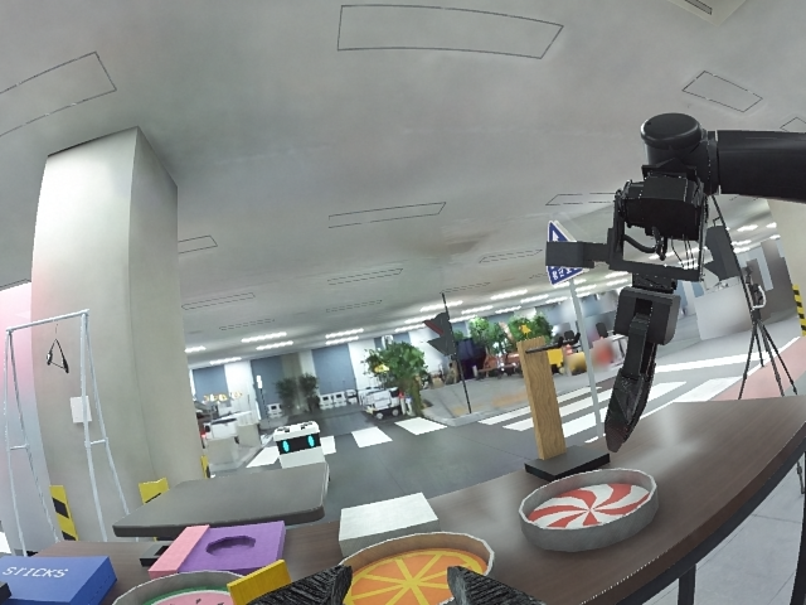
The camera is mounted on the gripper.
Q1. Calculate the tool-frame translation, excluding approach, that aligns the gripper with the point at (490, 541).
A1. 8.9 cm to the right / 12.4 cm down.

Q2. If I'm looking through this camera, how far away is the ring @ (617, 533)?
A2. 25.8 cm.

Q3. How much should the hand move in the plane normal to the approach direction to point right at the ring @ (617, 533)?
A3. 18.3 cm to the right / 8.4 cm down.

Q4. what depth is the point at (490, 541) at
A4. 33.7 cm.

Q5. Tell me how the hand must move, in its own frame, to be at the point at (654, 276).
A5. 24.1 cm to the right / 13.9 cm up / 18.5 cm forward.

